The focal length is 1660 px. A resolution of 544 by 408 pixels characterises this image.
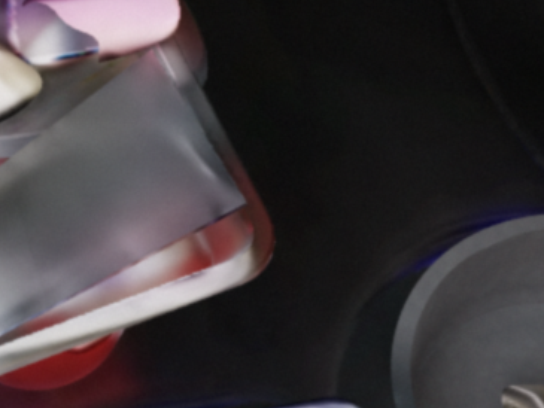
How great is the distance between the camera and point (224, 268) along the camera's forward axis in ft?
2.208

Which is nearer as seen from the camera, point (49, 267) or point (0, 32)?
point (49, 267)

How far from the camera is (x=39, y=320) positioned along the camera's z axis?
0.696 metres

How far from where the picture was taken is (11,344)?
0.649 meters

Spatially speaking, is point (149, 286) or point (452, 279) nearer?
point (149, 286)

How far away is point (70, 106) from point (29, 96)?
0.019 metres

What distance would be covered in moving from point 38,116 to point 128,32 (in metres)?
0.056

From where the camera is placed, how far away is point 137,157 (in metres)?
0.691

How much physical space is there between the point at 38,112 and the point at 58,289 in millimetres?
94

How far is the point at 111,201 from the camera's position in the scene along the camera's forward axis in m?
0.679

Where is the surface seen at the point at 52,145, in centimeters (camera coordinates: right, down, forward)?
(-9.2, -2.5, 69.3)

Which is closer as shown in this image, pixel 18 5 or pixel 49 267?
pixel 49 267

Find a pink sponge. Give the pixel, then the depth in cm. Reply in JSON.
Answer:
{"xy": [109, 14], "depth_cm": 73.1}

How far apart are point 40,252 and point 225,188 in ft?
0.265

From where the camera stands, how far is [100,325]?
2.154ft

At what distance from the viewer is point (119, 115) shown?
27.66 inches

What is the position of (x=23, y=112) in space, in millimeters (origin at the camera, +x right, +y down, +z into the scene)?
(-108, -40, 713)

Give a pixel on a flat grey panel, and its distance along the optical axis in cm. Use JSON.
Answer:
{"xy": [40, 231], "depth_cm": 67.0}

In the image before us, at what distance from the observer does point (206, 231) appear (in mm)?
715
